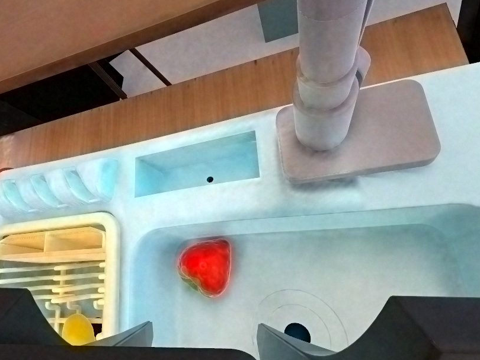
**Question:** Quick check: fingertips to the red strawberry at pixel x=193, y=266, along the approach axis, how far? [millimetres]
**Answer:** Approximately 48 millimetres.

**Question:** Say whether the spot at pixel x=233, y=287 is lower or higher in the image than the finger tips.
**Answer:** Higher.

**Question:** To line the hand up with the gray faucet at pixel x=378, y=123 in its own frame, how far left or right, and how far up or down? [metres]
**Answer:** Right: 0.094 metres; up: 0.101 metres.

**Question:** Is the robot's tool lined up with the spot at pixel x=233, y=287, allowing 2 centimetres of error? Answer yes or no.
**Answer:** No.

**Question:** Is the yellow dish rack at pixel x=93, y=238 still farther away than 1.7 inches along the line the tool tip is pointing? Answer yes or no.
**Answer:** Yes.

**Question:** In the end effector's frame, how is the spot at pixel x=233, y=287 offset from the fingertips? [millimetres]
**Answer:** Right: 21 millimetres; down: 33 millimetres; forward: 64 millimetres.

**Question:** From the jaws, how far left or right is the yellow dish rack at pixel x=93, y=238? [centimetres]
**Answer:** Left: 9.1 centimetres.

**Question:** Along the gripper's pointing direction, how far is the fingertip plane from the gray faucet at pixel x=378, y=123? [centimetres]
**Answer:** Approximately 4.6 centimetres.

